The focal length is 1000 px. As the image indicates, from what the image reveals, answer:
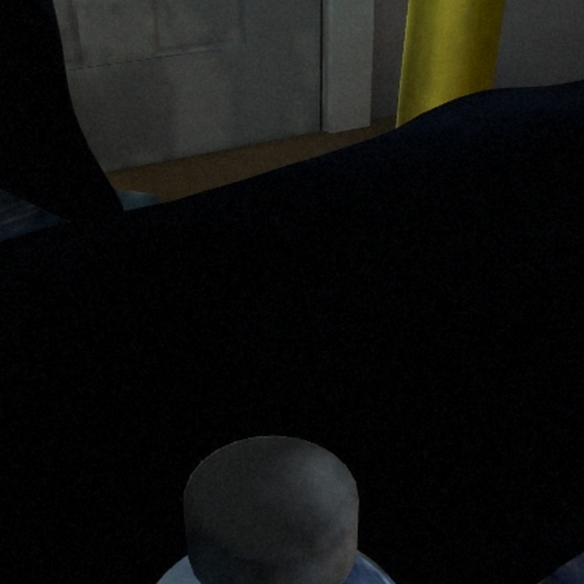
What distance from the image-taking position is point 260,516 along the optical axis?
15.9 cm

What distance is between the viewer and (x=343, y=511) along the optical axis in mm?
160

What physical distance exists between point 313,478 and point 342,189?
18.9 centimetres

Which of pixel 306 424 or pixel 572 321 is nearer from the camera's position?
pixel 306 424

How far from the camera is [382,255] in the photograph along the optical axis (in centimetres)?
31.7

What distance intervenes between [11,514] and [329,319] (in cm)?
10.8

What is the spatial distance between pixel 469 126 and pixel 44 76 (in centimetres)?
48.5

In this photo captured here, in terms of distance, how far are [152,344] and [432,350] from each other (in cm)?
8.4

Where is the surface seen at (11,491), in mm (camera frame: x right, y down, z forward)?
(-73, 52, 259)

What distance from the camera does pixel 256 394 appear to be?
11.39 inches

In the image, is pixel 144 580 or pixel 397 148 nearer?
pixel 144 580

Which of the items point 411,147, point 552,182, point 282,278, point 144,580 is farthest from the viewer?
point 411,147

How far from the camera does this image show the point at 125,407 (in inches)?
10.96

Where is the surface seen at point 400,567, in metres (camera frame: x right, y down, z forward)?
(0.033, 0.085, 0.307)

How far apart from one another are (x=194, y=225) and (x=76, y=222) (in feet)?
0.143

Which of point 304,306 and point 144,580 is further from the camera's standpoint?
point 304,306

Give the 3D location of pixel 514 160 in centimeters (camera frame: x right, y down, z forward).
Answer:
(7.8, -4.6, 35.0)

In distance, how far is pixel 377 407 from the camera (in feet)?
0.974

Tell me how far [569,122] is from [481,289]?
0.093 metres

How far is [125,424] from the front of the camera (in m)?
0.276

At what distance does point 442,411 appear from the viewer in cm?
30.0

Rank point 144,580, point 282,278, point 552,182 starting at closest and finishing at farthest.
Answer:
1. point 144,580
2. point 282,278
3. point 552,182

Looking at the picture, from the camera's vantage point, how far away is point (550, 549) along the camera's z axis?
0.321 m
